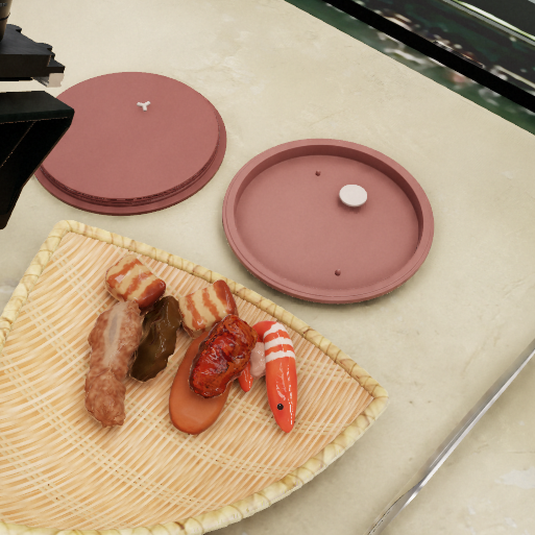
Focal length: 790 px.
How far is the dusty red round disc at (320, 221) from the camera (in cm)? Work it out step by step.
Real span: about 14.3 cm
Edges: (222, 221), (433, 221)
Span in the image = 433 - 222 = 211 px
Distance = focal length * real span / span in the image = 790 * 14.3 / 211 = 53.5 cm
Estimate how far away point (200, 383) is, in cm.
43.0
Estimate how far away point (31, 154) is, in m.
0.38
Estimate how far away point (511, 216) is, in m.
0.56
